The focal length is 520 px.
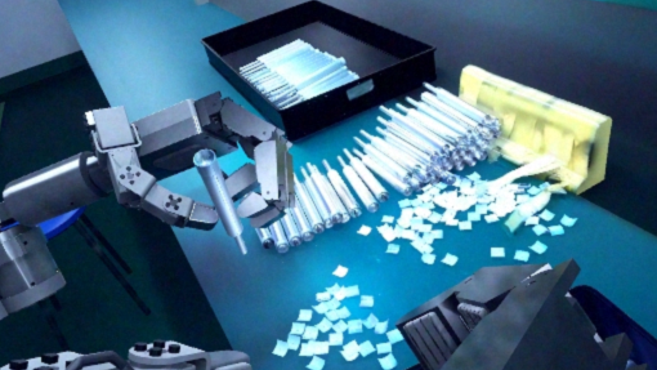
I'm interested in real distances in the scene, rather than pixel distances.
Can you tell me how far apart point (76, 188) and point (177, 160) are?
102 mm

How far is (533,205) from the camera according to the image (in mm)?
632

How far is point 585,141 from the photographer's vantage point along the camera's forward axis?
619mm

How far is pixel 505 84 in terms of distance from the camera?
2.374 feet

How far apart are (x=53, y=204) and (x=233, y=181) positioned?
0.585ft

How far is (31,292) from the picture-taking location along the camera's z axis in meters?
0.54

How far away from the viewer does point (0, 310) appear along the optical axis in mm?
532

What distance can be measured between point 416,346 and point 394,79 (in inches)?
31.14

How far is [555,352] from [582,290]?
397 mm

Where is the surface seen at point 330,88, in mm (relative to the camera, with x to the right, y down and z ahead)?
(4, -167, 908)

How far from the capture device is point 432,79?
96.6cm

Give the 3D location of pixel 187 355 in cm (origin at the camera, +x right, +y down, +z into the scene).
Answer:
(-4.5, 5.4, 16.5)

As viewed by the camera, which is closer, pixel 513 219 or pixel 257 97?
pixel 513 219

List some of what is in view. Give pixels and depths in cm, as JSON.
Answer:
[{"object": "long whitish cylinder", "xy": [379, 145], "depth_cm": 76.0}, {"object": "pale yellow block", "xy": [530, 117], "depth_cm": 68.7}]

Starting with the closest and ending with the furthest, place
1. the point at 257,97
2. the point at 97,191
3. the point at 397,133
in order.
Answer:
the point at 97,191
the point at 397,133
the point at 257,97

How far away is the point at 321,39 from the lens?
4.108ft

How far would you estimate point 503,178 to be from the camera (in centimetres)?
68.6

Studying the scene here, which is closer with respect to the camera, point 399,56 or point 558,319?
point 558,319
